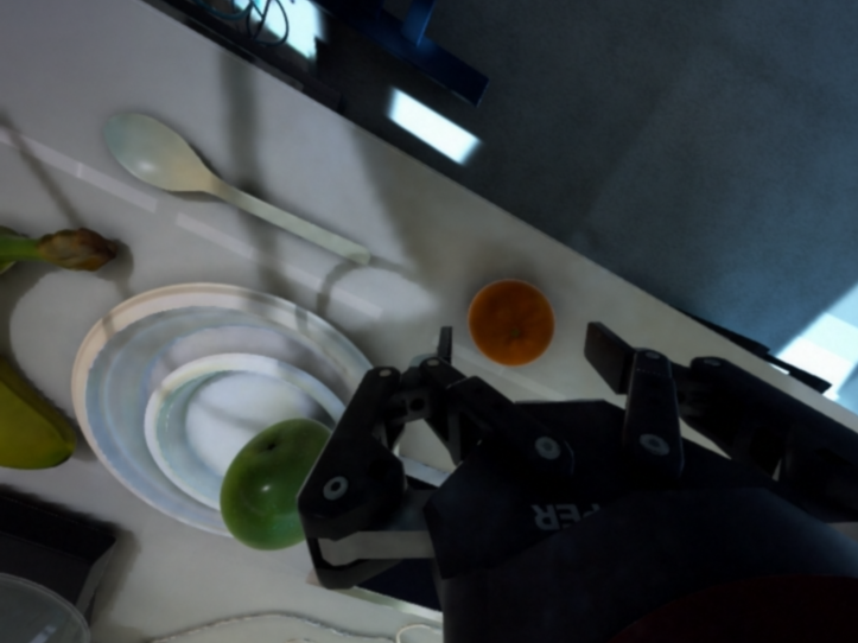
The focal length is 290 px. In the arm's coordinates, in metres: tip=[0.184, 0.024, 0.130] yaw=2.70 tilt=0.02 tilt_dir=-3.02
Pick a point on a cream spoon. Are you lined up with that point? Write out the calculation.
Cream spoon: pixel (133, 144)
Going straight down, the gripper lands at: (506, 316)
Error right in the image: about -0.212 m
Error up in the image: about 0.111 m
Image right, in the arm's axes = (cos(yaw), sin(yaw)) = (cos(2.70), sin(2.70)) = (-0.904, 0.427)
Image up, in the arm's axes = (-sin(yaw), cos(yaw)) = (-0.427, -0.904)
Move = error right * image right + error up * image up = -0.212 * (-0.904, 0.427) + 0.111 * (-0.427, -0.904) = (0.144, -0.191) m
Goal = tip + move = (0.184, 0.024) + (0.144, -0.191) = (0.328, -0.167) m
Length of the move = sqrt(0.144^2 + (-0.191)^2) = 0.239 m
Lined up (within 0.02 m)? 0.239 >= 0.02, so no
